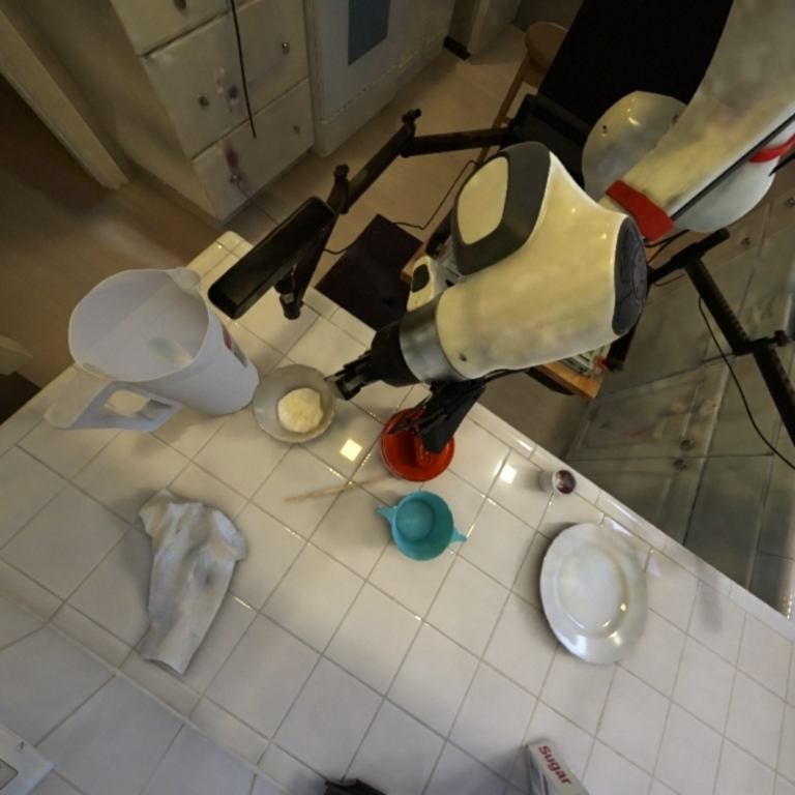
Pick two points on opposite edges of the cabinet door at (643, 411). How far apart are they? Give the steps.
Real size ≈ 58.7 cm
Edges: (584, 413), (720, 410)
Apparent size = √((720 − 584)² + (413 − 410)²) = 136 px
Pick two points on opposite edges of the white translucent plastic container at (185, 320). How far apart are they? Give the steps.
Real size ≈ 19.3 cm
Edges: (143, 269), (153, 430)
Apparent size = √((153 − 143)² + (430 − 269)²) = 161 px
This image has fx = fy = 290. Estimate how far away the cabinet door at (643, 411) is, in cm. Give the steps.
Depth = focal length × real size ÷ apparent size = 290 × 58.7 ÷ 136 = 125.2 cm
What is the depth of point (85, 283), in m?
1.379
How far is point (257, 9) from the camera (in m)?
1.069
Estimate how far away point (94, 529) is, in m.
0.414
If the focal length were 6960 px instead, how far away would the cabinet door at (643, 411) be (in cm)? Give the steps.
Depth = focal length × real size ÷ apparent size = 6960 × 58.7 ÷ 136 = 3004.1 cm
